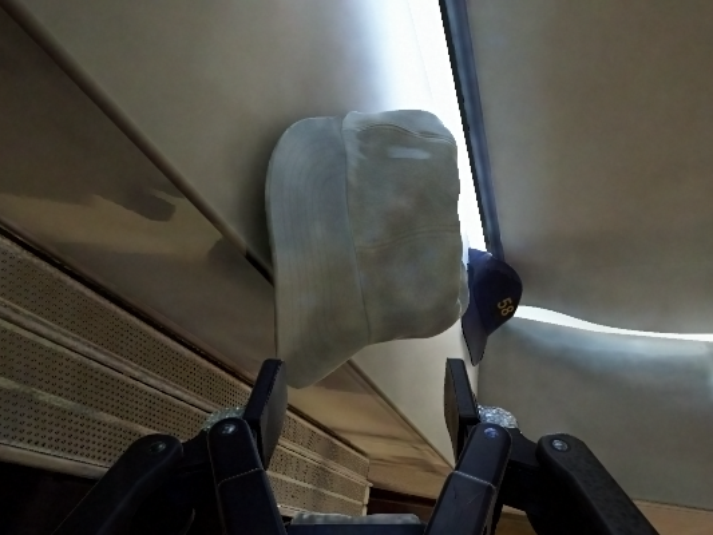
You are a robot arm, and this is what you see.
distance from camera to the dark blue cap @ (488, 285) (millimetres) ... 839
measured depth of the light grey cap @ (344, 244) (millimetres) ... 264
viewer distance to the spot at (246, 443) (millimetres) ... 128
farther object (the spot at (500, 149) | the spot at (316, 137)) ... spot at (500, 149)
